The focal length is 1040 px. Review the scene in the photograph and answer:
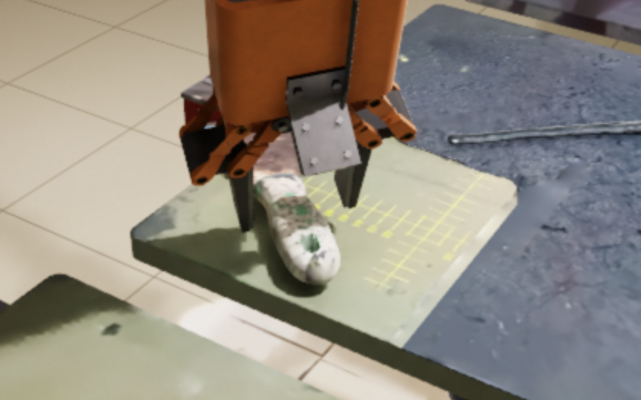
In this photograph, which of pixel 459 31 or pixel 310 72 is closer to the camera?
pixel 310 72

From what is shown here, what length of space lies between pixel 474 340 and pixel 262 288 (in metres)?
0.118

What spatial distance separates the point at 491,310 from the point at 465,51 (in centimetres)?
31.3

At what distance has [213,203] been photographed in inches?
25.11

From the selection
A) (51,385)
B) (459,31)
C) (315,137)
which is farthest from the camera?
(459,31)

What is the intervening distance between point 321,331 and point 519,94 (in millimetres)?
287

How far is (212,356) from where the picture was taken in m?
0.524

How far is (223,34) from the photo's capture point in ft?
1.411

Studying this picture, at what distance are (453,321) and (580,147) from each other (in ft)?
0.677

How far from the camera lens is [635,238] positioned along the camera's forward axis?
61.4 centimetres

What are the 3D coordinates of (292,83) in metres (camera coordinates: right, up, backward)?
(-0.013, 0.052, -0.463)

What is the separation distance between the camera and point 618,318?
554mm

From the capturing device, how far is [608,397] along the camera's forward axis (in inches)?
19.88

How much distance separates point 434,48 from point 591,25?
155mm

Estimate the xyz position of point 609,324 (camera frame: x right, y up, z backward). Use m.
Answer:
(0.153, -0.066, -0.550)

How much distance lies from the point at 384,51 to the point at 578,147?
10.86 inches

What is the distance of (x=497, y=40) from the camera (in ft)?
2.733

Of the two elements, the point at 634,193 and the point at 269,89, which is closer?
the point at 269,89

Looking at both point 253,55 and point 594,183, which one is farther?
point 594,183

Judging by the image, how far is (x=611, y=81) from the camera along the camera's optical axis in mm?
777

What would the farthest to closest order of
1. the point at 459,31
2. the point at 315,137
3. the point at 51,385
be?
the point at 459,31 > the point at 51,385 > the point at 315,137

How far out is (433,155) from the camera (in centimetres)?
68.7

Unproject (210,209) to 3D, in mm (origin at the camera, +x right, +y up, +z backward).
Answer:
(-66, -6, -632)
